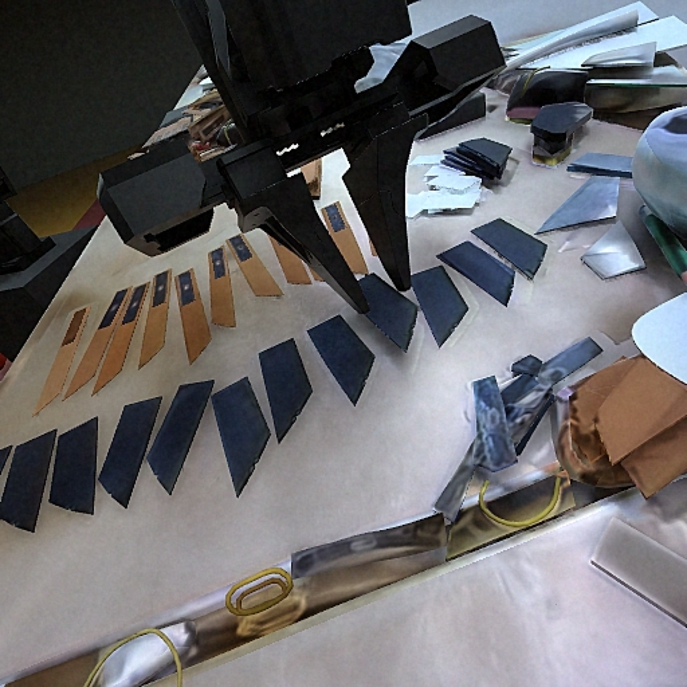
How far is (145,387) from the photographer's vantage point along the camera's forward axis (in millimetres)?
241

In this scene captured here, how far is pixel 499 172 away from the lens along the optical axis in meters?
0.291

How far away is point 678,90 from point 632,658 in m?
0.394

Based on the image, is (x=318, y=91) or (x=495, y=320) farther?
(x=495, y=320)

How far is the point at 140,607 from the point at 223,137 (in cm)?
59.5

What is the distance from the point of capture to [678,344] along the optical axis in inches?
5.31

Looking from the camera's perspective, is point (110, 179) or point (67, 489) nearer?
point (110, 179)

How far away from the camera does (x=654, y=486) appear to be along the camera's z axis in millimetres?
117

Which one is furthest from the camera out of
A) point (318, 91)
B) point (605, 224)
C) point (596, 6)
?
point (596, 6)

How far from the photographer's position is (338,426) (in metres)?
0.181

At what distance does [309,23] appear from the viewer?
0.111m

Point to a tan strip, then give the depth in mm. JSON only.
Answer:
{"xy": [130, 310], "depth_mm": 316}

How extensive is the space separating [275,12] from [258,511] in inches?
6.57

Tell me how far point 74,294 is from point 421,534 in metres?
0.386

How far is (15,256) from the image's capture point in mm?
478

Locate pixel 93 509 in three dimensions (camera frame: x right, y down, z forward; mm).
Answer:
(-115, 76, 183)

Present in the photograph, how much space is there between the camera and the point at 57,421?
240mm

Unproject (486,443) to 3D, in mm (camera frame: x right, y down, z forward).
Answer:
(52, 36, 144)
